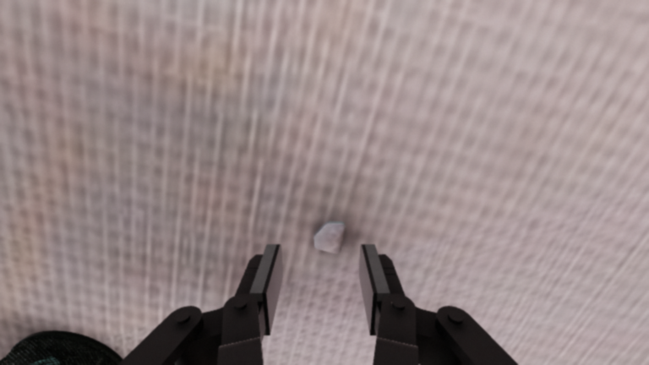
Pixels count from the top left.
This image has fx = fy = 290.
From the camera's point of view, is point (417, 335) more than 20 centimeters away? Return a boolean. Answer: false
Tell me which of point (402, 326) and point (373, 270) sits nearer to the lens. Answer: point (402, 326)
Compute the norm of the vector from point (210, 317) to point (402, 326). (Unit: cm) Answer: ~6.8 centimeters
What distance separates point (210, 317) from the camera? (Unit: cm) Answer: ~10.8 centimeters
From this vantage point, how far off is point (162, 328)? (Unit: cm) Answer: ~9.7 centimeters
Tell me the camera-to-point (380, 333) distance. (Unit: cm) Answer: ~9.6 centimeters
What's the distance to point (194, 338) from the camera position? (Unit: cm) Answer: ~9.9 centimeters
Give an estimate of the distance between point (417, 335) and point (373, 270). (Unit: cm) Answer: ~3.1 centimeters
